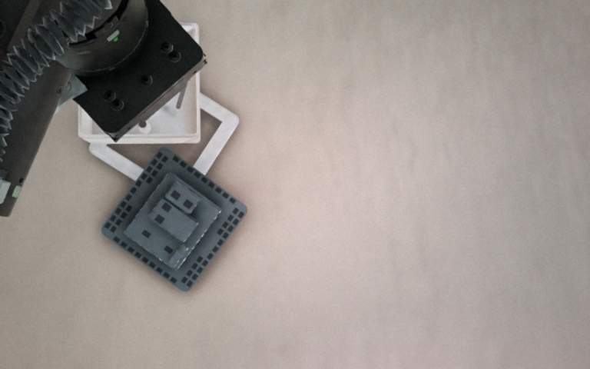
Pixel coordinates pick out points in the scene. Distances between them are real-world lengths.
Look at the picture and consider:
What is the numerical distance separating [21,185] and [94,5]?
0.095 m

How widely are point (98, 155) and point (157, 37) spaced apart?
18.0 cm

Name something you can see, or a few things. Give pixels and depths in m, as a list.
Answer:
- socket module (182, 220): 0.426 m

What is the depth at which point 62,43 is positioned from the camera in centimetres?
15.3

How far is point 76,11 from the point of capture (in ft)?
0.487

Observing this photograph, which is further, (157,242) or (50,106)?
(157,242)

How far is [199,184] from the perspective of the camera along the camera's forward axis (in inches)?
17.52

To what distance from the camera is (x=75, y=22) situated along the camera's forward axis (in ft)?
0.488

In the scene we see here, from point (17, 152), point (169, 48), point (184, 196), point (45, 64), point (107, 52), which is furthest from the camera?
point (184, 196)

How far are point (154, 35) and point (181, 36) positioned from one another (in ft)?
0.045

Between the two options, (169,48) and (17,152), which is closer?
(17,152)

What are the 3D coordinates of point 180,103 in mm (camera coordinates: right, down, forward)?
(-89, -63, 457)

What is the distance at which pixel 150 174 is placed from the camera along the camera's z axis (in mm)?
443

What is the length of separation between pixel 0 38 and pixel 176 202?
0.259m

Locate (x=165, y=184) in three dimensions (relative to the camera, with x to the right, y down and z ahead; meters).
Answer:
(-0.095, 0.000, 0.431)

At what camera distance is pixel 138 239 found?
0.433m

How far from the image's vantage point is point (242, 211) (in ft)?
1.469

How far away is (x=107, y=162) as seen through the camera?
1.488 ft
